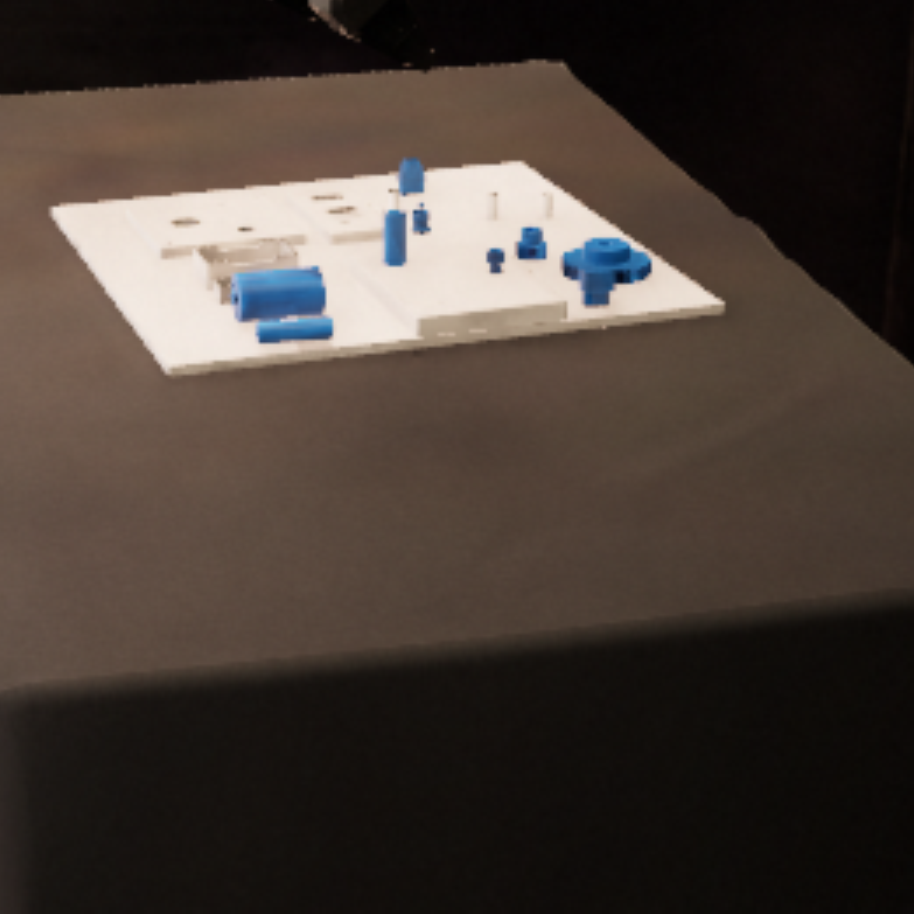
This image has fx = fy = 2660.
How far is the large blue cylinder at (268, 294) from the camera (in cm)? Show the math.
True size ~ 6.3 cm
Edges: (231, 298), (325, 290)
Apparent size = sqrt((325 - 231)**2 + (298 - 290)**2) = 94 px
Distance from the camera = focal length * true size / apparent size = 2660 * 6.3 / 94 = 178.3 cm
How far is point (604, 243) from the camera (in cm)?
185.5
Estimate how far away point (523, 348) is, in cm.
172.8
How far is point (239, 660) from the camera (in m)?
1.300
